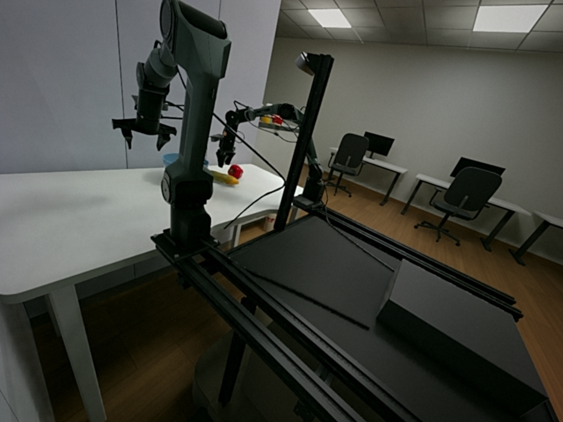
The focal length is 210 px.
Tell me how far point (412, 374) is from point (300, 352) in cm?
32.2

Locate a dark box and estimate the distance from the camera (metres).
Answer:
[427,302], 0.481 metres

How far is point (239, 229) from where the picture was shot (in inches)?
66.15

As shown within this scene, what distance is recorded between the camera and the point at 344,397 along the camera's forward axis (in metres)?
0.549

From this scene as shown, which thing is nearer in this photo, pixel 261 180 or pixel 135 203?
pixel 135 203

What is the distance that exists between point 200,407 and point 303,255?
0.713m

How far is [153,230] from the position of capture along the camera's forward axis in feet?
2.019

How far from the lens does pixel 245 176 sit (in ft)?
4.188

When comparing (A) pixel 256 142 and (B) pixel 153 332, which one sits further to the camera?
(A) pixel 256 142

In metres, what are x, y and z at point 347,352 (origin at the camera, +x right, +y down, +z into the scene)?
(0.125, 0.270, 0.400)

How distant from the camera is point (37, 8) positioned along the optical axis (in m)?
0.594

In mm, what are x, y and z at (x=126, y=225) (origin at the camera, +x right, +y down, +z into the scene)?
(-454, 41, 605)

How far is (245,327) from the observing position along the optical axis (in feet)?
1.208

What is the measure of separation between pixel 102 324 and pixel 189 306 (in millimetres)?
402

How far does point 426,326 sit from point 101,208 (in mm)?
916

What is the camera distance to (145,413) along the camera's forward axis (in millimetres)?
804

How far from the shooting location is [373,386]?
339 millimetres

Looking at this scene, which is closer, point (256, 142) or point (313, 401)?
point (313, 401)
